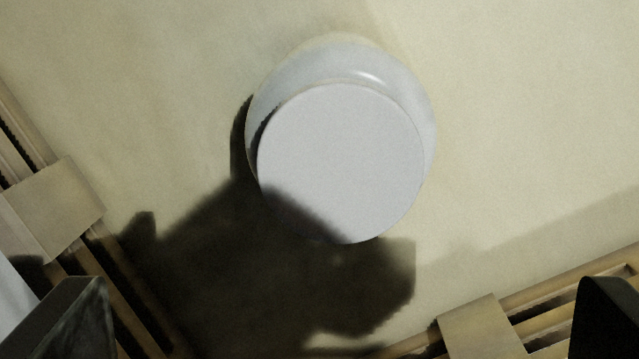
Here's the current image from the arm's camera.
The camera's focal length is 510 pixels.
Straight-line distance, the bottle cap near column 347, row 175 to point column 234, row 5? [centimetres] approximately 11.6cm
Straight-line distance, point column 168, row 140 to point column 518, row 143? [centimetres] approximately 15.3cm
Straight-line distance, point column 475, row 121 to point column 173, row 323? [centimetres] approximately 17.3cm
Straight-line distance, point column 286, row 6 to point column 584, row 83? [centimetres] approximately 12.9cm
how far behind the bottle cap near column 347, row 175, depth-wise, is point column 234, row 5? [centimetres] approximately 8.4cm
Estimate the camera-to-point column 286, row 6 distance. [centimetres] approximately 20.6cm
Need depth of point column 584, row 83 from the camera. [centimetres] approximately 21.3cm
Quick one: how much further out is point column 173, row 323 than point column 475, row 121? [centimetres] approximately 3.4cm
